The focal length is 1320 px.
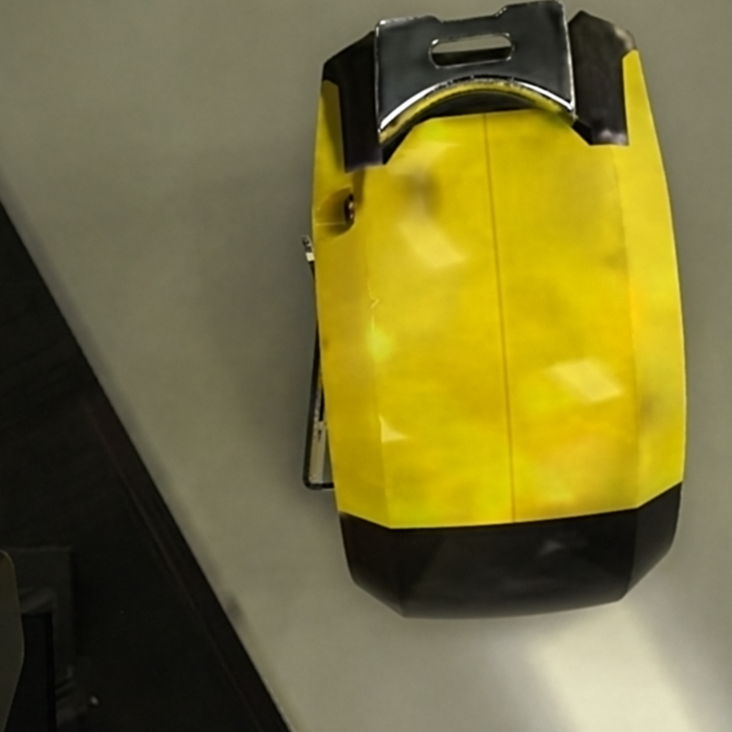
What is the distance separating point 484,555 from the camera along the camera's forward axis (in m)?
0.165

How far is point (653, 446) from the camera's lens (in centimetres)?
15.9

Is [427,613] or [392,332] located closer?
[392,332]

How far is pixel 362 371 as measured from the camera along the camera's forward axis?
15.7 centimetres

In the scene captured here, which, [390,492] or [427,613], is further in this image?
[427,613]

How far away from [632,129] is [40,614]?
1118 mm

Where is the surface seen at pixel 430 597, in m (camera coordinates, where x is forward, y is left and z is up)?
(0.173, -0.008, -0.030)

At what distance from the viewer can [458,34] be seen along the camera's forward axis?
0.158 meters

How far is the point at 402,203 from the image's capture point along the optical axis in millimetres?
159

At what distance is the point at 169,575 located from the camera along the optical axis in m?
1.288

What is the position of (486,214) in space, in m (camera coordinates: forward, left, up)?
(0.158, -0.014, 0.018)

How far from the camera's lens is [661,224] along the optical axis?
161 mm

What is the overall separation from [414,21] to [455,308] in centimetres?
3.4

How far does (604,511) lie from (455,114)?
5.2 centimetres

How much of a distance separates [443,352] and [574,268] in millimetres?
18

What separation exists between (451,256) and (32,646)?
3.660 feet

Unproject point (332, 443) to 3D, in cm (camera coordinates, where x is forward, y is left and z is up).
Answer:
(16.3, 0.4, -0.9)

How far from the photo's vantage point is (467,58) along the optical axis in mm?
160

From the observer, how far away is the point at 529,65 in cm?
15.8

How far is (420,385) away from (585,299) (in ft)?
0.071
